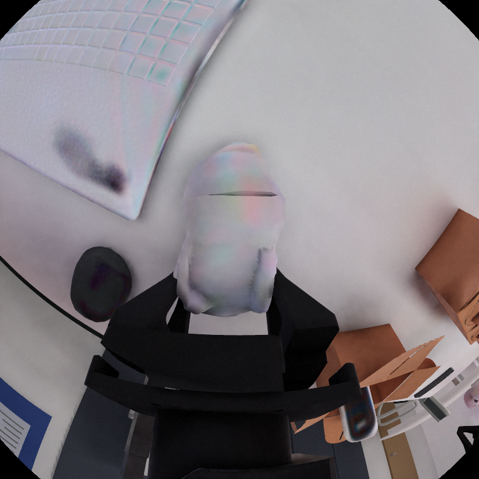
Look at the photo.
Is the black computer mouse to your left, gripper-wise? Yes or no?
Yes.

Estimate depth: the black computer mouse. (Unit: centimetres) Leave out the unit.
17.2

